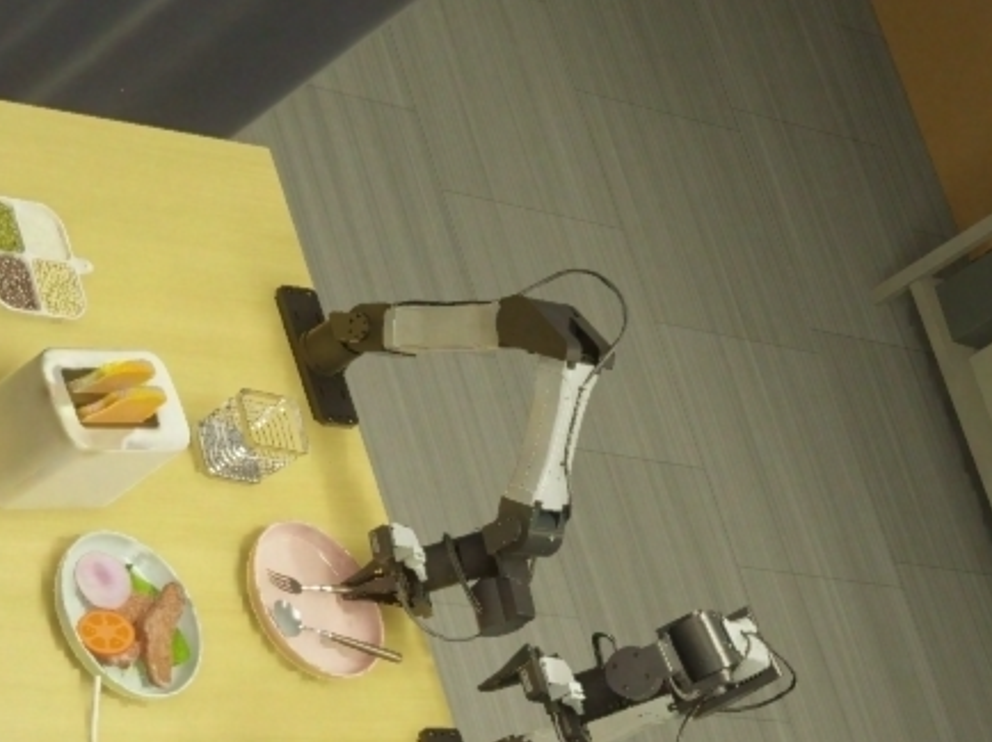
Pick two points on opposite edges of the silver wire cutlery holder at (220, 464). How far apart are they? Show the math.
True span ≈ 14.8 cm
Opposite edges: (199, 467), (299, 405)
Apparent span = sqrt((299 - 199)^2 + (467 - 405)^2) = 118 px
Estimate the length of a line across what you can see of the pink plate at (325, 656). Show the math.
True span ≈ 20.8 cm
Opposite edges: (274, 525), (350, 677)
Apparent span = sqrt((350 - 274)^2 + (677 - 525)^2) = 170 px
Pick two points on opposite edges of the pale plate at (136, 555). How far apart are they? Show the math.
True span ≈ 21.5 cm
Opposite edges: (64, 552), (191, 679)
Apparent span = sqrt((191 - 64)^2 + (679 - 552)^2) = 180 px
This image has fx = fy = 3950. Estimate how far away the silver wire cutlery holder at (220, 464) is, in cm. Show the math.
Depth = focal length * true span / apparent span = 3950 * 14.8 / 118 = 495.4 cm
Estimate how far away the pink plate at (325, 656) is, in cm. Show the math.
Depth = focal length * true span / apparent span = 3950 * 20.8 / 170 = 483.3 cm
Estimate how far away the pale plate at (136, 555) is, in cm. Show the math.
Depth = focal length * true span / apparent span = 3950 * 21.5 / 180 = 471.8 cm
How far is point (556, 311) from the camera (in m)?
4.78
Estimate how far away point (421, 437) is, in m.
6.41
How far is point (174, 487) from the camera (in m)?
4.75
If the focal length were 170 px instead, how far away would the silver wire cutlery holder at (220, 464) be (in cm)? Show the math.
Depth = focal length * true span / apparent span = 170 * 14.8 / 118 = 21.3 cm
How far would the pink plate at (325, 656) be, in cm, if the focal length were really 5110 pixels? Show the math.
Depth = focal length * true span / apparent span = 5110 * 20.8 / 170 = 625.2 cm
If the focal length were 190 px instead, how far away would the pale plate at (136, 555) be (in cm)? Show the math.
Depth = focal length * true span / apparent span = 190 * 21.5 / 180 = 22.7 cm
